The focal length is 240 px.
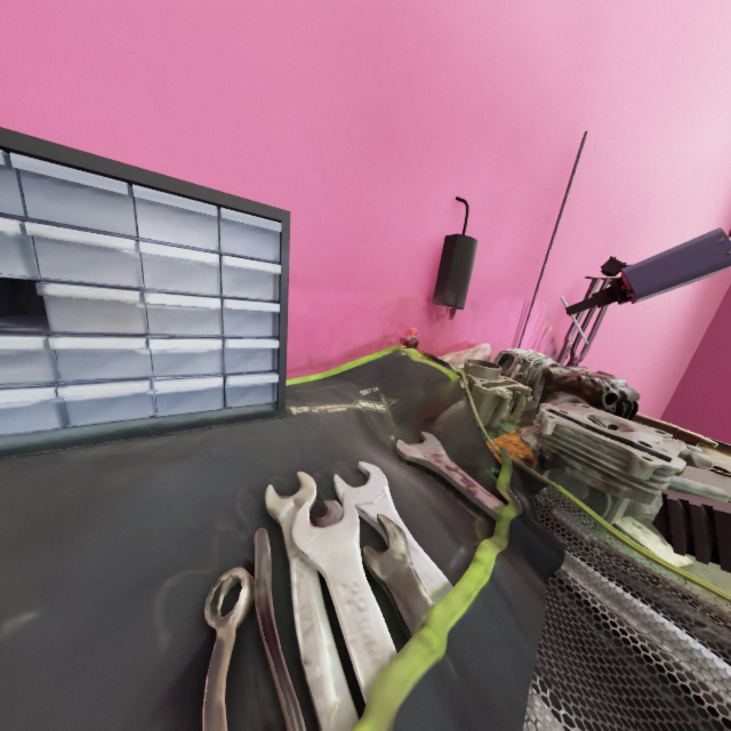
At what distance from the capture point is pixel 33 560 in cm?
11.9

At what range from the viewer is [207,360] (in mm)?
236

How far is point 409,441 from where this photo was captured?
334 mm

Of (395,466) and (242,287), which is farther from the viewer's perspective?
(395,466)

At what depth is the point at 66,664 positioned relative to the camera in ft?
0.307

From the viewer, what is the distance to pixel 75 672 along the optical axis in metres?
0.093

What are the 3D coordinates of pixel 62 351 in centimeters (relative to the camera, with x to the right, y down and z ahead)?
(-22.9, -1.1, 18.5)

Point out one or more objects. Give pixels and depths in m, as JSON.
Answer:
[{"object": "open-ended wrench", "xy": [342, 716], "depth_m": 0.092}]

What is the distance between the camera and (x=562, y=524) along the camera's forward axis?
206 millimetres

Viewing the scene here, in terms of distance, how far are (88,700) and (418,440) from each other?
30.5 centimetres

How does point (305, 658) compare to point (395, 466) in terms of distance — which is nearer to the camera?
point (305, 658)

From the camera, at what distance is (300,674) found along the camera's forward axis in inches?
4.11

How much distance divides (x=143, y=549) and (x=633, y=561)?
12.65 inches

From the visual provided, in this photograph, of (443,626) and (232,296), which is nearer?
(443,626)

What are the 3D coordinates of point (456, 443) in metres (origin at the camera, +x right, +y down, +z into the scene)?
(0.119, 0.102, 0.321)

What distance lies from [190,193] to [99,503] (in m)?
0.227

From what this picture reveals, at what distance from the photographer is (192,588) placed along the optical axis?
0.394 ft

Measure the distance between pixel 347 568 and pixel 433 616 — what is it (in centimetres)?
4.5
